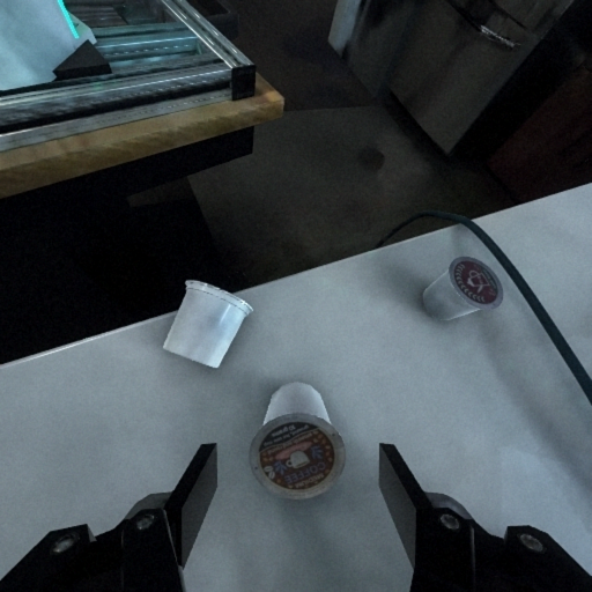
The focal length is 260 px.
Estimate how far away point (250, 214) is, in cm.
135.5
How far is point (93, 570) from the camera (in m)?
0.07
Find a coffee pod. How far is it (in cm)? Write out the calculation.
Pixel: (289, 443)
Edges: (249, 466), (330, 424)
Apparent span = sqrt((330 - 249)**2 + (466 - 424)**2) = 91 px
Physical span ~ 4.8 cm
Distance from the camera = focal length * physical span / apparent span = 260 * 4.8 / 91 = 13.7 cm
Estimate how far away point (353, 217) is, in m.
1.50
